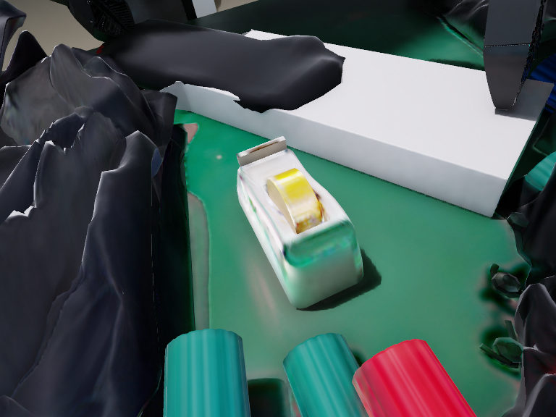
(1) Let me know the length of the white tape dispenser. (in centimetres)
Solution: 11.8 centimeters.
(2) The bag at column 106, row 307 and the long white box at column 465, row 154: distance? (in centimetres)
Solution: 24.4 centimeters.
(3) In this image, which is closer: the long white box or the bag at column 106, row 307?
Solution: The bag.
